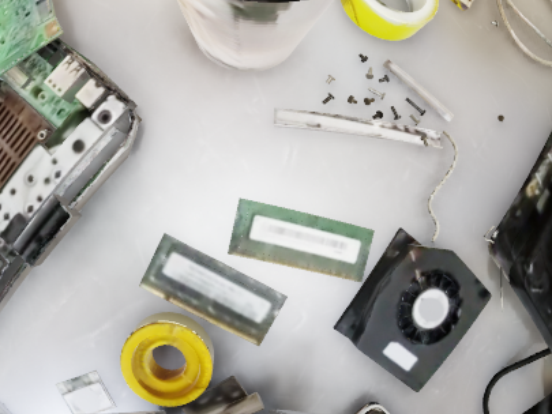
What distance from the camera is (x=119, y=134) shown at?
0.145 m

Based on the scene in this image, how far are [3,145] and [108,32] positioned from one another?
0.079m

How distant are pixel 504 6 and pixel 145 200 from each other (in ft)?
0.856

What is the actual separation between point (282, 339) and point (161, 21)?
17.4cm

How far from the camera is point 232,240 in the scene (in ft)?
0.562

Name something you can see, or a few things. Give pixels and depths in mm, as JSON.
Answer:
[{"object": "black cooling fan", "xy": [432, 307], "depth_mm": 174}]

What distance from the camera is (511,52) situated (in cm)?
19.6

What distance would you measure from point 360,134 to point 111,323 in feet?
0.511

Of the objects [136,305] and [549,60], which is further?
[549,60]

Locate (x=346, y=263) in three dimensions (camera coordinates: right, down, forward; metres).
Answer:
(0.035, 0.027, 0.178)

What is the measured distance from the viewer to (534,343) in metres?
0.201

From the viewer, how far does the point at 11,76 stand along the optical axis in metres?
0.140

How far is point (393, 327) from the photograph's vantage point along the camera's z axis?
0.171 m

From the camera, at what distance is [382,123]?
0.594ft

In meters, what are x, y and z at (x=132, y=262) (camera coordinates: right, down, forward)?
(-0.069, 0.025, 0.166)

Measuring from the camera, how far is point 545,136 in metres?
0.200

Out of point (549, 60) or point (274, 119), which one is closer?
point (274, 119)
